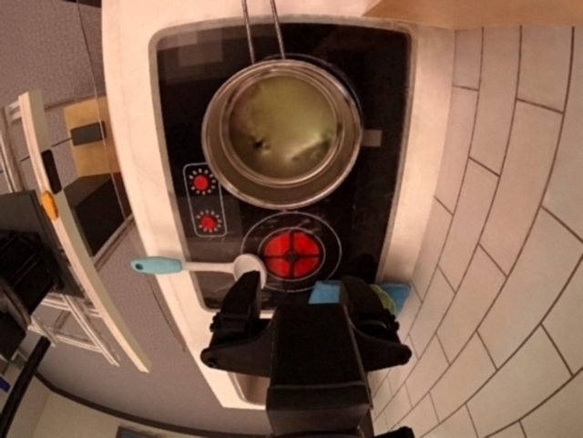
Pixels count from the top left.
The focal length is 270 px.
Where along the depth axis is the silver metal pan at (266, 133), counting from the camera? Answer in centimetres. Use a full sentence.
Relative to the camera, the silver metal pan at (266, 133) sits at a depth of 18.5 cm.

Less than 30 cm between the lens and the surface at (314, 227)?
yes

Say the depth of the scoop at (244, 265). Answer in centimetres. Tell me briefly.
The depth of the scoop at (244, 265) is 24.5 cm.

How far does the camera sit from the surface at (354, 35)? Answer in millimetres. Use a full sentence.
The distance from the camera to the surface at (354, 35) is 151 mm.

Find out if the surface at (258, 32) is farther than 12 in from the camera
no

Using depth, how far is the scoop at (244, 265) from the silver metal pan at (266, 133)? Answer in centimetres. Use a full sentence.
The scoop at (244, 265) and the silver metal pan at (266, 133) sit about 12.2 cm from each other.

